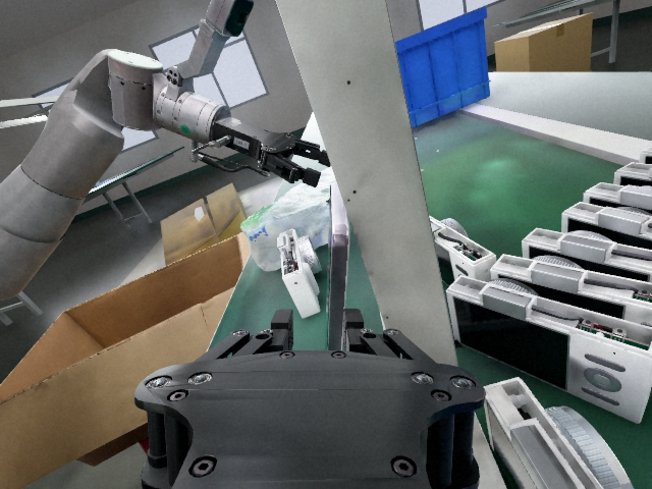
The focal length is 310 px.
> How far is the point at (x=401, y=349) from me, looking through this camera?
roughly 4.3in
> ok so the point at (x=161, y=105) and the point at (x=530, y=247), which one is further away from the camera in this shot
the point at (x=161, y=105)
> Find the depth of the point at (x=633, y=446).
roughly 6.9in
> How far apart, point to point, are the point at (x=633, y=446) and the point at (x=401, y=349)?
roughly 7.0in
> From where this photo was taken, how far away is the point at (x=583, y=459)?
roughly 5.4in
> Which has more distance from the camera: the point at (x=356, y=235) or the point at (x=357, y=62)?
the point at (x=356, y=235)
